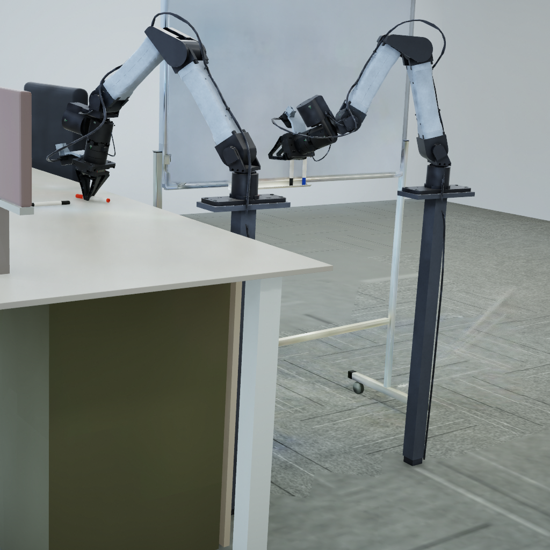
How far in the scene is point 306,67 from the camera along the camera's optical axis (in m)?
2.80

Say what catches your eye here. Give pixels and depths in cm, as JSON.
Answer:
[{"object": "whiteboard marker tray", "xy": [275, 185], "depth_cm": 280.2}]

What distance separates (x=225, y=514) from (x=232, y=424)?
0.725 feet

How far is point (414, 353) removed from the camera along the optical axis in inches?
108.52

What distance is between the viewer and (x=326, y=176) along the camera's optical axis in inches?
115.17

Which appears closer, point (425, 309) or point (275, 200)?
point (275, 200)

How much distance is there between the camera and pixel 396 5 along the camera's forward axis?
2973mm

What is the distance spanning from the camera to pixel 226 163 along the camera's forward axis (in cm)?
225.2

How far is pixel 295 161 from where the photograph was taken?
2843 mm

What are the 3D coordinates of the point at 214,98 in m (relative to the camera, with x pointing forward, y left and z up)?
(2.263, 0.140, 0.404)

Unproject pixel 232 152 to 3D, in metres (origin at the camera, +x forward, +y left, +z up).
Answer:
(2.241, 0.097, 0.279)

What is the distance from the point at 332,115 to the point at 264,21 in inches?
14.17

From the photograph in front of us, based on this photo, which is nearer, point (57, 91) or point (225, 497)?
point (225, 497)

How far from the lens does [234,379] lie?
221.1cm

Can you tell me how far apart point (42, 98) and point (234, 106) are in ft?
3.07

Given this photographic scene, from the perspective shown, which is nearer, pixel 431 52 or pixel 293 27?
pixel 431 52

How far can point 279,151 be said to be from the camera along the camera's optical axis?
269.3 centimetres

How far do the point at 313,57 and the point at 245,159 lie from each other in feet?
2.23
